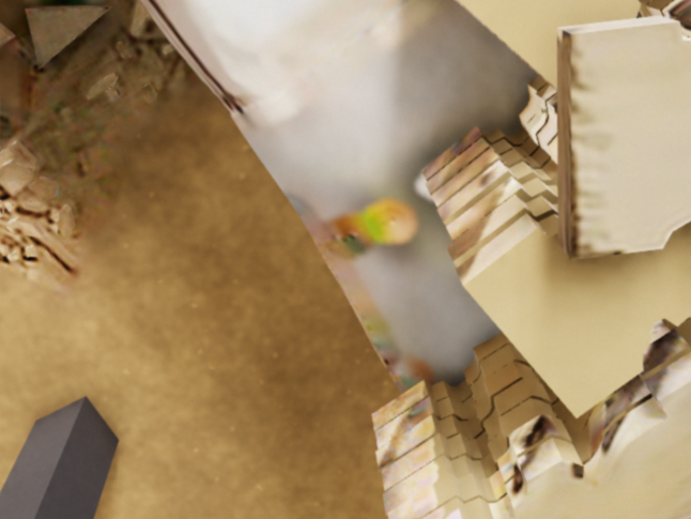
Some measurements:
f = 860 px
Q1. depth from camera for the surface at (474, 248)
(in cm)
A1. 27.7 centimetres

Q2. what is distance of the brown stepped block at (501, 147) to the camera
(in cm)
A2. 32.9 centimetres

Q3. Need the farther of the surface at (647, 156) and the surface at (473, 453) from the camera.
A3. The surface at (473, 453)

Q4. Estimate, in the real 3D scene, the distance from the surface at (672, 466) to the surface at (474, 248). (in cm)
A4. 10.6 centimetres

Q5. From where this photo was taken, how far away is the surface at (676, 257), in cm?
A5. 26.8 centimetres

